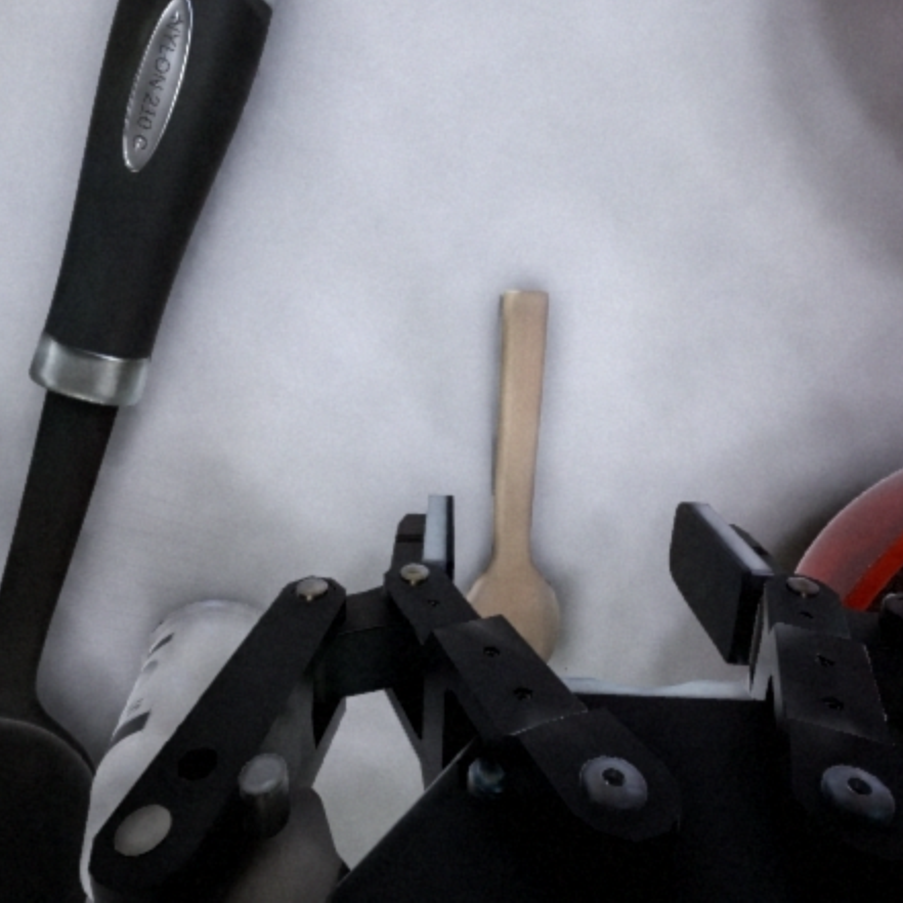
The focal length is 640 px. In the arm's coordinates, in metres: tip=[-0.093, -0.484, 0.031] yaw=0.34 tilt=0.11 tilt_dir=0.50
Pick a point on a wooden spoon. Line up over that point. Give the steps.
Wooden spoon: pixel (510, 557)
Where the gripper would land: (534, 480)
Error right in the picture ≈ -0.007 m
Error up in the picture ≈ -0.024 m
Picture right, in the arm's axes = (cos(yaw), sin(yaw)) = (cos(0.34), sin(0.34)) = (0.943, 0.333)
Picture up, in the arm's axes = (-sin(yaw), cos(yaw)) = (-0.333, 0.943)
Move = error right · picture right + error up · picture up = -0.007 · (0.943, 0.333) + (-0.024) · (-0.333, 0.943) = (0.001, -0.025) m
New position = tip + move = (-0.093, -0.484) + (0.001, -0.025) = (-0.092, -0.509) m
Length of the move = √(0.001² + (-0.025)²) = 0.025 m
Lined up before moving (within 0.02 m)? 0.025 ≥ 0.02, so no
